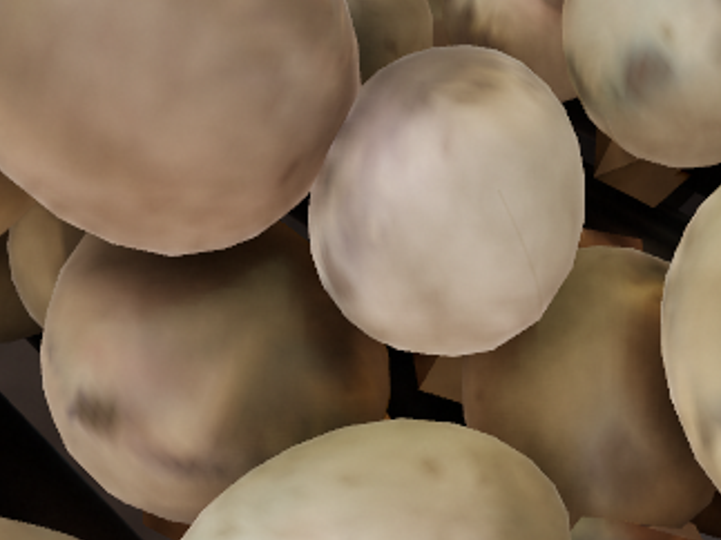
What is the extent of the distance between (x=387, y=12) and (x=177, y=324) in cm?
5.9

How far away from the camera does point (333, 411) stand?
5.79 inches

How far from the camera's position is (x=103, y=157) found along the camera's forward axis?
130 mm

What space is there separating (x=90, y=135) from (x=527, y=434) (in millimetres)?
69

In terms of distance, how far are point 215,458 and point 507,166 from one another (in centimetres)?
5.3

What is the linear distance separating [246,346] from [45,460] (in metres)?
0.091

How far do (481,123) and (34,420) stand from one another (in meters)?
1.306

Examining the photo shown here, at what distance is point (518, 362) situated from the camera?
15.5 cm

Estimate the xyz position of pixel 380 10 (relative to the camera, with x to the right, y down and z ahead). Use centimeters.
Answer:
(0.3, -4.0, 17.1)

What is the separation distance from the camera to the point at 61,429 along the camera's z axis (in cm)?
15.4

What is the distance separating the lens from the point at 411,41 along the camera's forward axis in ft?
0.574

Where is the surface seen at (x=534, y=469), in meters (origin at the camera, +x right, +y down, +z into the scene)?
(0.022, 0.025, 0.139)

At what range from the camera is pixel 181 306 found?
150mm

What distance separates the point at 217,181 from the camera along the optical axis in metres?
0.135

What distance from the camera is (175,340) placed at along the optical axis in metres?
0.147

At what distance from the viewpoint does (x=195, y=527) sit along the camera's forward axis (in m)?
0.131

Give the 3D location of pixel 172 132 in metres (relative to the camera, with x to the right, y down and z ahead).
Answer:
(-0.021, -0.016, 0.130)
